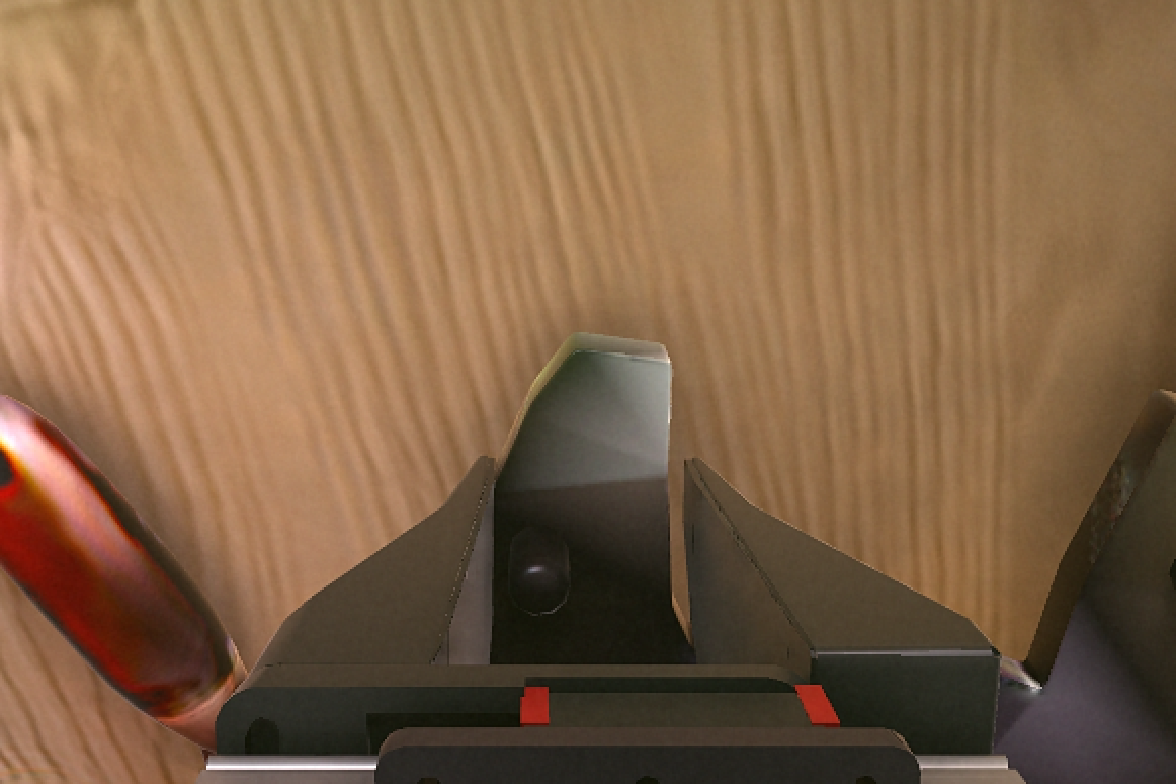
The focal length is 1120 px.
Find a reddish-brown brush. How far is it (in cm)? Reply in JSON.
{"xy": [69, 523], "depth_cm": 19.7}
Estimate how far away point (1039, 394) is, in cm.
21.3
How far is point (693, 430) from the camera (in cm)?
21.6
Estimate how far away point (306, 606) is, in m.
0.133
